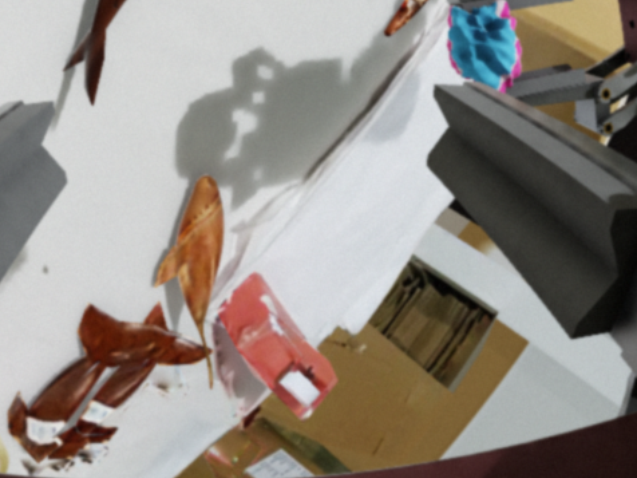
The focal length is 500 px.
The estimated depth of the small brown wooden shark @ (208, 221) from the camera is 39 cm.
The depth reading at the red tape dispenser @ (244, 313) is 52 cm.
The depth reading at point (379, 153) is 58 cm.
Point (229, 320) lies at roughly 51 cm from the camera.
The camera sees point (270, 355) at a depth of 53 cm.
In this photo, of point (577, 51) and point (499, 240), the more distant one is point (577, 51).
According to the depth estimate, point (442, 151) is 11 cm from the camera.
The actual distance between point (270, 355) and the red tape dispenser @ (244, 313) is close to 5 cm.
